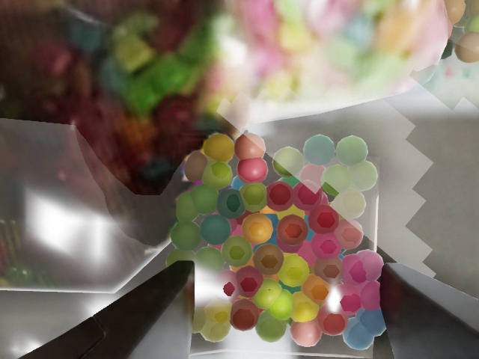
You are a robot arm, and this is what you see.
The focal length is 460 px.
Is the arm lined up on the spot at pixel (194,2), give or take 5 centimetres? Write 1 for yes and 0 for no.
0

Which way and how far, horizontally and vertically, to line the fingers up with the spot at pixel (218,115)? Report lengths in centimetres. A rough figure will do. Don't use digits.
Left: two centimetres, then up: four centimetres.

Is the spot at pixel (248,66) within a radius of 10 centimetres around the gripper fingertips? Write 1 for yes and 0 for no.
1

